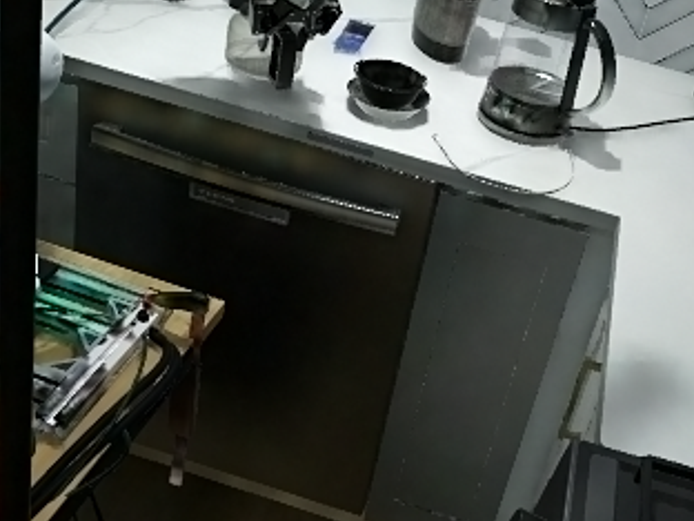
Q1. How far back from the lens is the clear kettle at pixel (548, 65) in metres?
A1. Approximately 1.62 meters.

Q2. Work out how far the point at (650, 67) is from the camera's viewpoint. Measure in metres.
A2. Approximately 2.04 meters.

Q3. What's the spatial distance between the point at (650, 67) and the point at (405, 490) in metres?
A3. Approximately 0.94 meters.

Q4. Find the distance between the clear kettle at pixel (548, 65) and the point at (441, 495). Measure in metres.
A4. Approximately 0.83 meters.

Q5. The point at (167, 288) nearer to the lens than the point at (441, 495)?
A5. Yes.

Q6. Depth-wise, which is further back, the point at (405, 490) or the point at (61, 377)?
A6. The point at (405, 490).

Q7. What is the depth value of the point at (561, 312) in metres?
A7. Approximately 1.69 meters.

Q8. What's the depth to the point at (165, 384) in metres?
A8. Approximately 1.39 meters.

